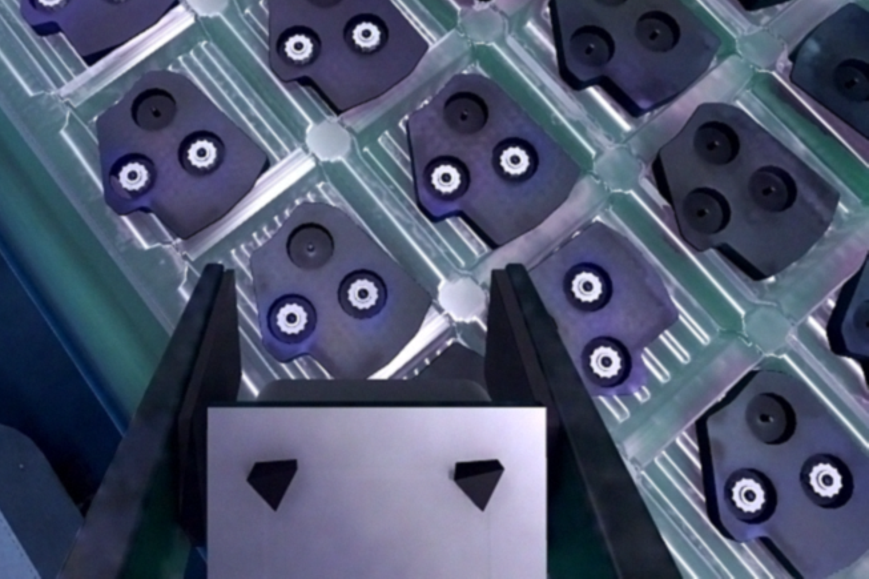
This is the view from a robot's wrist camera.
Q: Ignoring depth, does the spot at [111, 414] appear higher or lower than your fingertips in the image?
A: lower
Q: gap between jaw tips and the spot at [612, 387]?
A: 7.3 cm
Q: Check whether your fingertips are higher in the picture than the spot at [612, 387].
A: yes
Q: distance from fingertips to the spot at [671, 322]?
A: 8.7 cm
